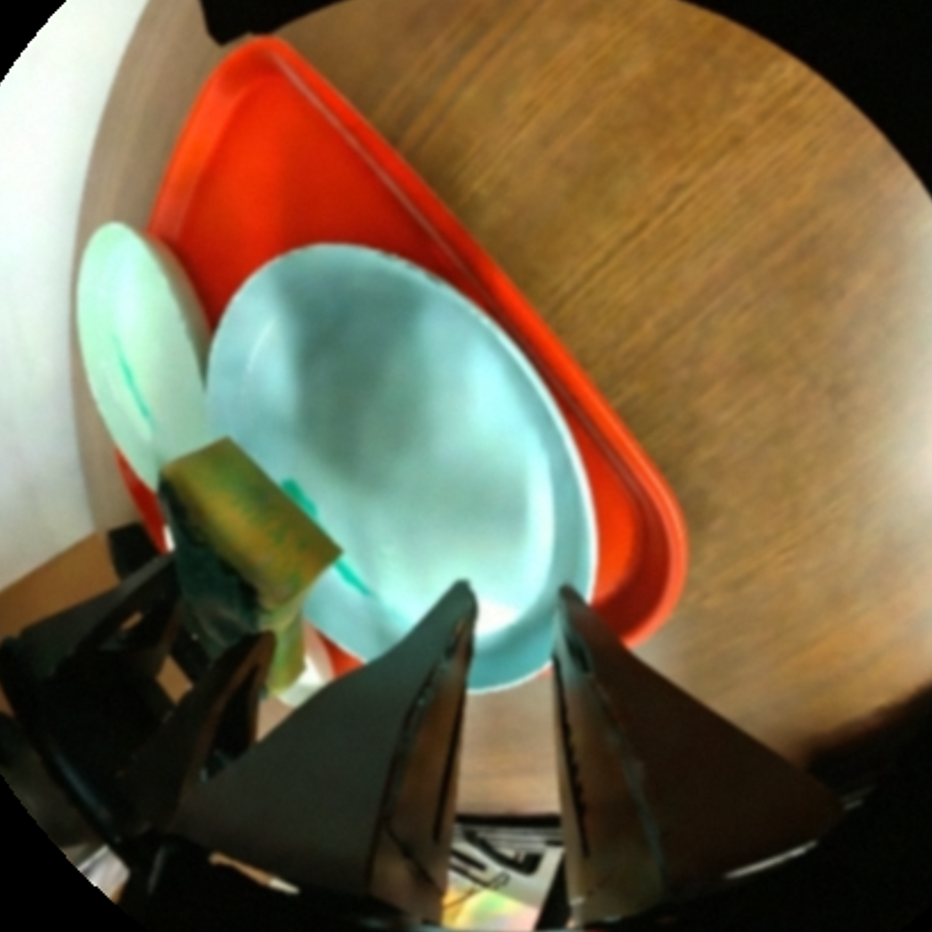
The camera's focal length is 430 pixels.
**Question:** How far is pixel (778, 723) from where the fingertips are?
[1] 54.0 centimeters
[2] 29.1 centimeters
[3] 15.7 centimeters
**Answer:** [3]

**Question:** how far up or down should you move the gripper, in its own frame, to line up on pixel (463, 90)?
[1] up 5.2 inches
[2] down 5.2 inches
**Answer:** [1]

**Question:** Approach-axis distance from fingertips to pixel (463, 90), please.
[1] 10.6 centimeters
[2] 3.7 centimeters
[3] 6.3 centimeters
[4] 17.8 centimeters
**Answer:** [3]

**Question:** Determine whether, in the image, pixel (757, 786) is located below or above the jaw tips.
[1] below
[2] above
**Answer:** [1]

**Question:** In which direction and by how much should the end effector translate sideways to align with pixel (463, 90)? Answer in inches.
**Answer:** Left 0.7 inches

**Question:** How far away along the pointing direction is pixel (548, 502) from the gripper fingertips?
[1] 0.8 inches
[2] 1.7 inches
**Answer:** [2]

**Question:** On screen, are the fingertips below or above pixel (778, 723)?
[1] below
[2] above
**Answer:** [2]

